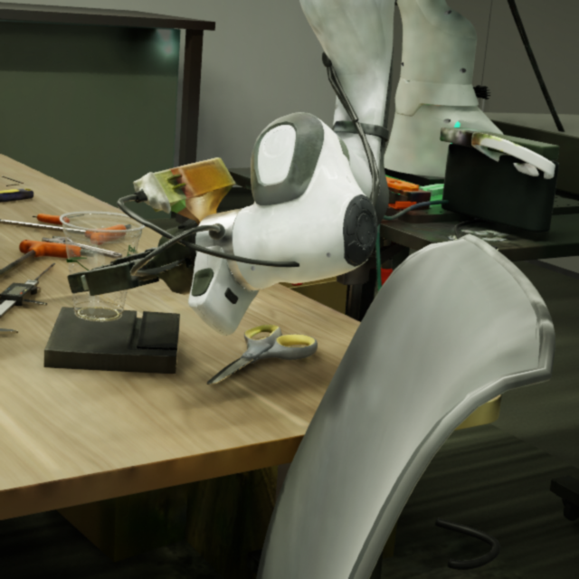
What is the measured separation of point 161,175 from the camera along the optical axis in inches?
44.95

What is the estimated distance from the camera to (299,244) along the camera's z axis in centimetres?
110.9

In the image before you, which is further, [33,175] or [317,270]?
[33,175]

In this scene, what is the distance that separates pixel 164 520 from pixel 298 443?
126.6 cm

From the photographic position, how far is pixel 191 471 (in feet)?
3.470

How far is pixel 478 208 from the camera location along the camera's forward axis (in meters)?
1.566

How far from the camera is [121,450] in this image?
105.1cm

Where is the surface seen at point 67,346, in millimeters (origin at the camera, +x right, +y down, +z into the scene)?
(-249, 63, 1262)

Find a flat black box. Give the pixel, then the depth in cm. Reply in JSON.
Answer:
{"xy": [149, 355], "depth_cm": 125.5}

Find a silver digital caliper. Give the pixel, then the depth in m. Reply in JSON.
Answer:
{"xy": [17, 292], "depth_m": 1.478}

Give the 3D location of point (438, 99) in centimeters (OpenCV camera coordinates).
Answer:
(22.2, -28.3, 167.9)

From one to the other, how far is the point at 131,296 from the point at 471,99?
0.598 m

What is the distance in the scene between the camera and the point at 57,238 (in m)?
1.805

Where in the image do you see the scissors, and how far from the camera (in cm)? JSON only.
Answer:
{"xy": [263, 348], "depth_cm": 134.0}

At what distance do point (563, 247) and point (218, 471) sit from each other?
25.72 inches

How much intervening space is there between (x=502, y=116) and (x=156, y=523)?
1067mm

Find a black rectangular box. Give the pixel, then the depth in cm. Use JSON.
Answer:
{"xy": [481, 188], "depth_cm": 155.7}

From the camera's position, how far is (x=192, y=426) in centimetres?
112.2

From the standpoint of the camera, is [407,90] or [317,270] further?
[407,90]

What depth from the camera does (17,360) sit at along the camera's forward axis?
1268 millimetres

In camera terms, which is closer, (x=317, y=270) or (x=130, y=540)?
(x=317, y=270)
